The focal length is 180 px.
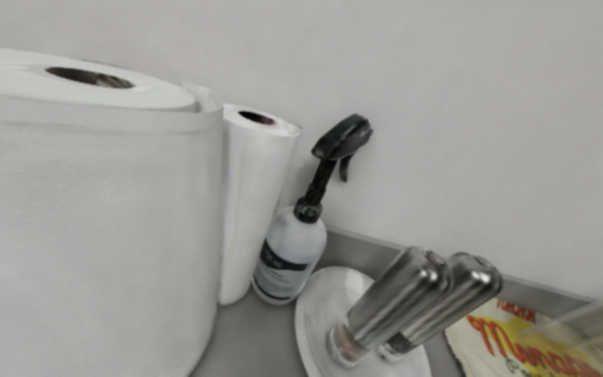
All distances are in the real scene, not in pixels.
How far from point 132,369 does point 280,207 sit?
0.253 meters

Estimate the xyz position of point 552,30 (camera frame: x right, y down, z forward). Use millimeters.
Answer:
(295, -186, 213)

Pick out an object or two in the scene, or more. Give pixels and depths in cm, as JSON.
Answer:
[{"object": "spray bottle", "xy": [305, 232], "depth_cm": 24.7}, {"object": "grinder", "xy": [356, 352], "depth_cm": 23.8}]

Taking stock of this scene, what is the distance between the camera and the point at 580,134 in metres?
0.270

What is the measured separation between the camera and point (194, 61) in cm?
23.8

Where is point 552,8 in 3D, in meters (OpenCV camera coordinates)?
(0.282, -0.202, 0.204)

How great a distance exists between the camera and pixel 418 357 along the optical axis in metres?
0.291

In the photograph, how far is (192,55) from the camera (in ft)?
0.770

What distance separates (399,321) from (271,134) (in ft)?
0.757

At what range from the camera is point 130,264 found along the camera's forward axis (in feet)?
0.301

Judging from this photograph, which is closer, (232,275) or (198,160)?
(198,160)

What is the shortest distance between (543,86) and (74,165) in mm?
455

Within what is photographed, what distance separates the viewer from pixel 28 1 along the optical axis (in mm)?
213

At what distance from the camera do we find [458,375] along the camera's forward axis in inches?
12.04

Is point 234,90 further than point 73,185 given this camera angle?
Yes

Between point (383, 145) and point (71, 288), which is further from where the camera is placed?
point (383, 145)

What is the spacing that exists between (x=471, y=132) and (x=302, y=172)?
264 mm

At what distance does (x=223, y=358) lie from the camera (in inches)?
9.13
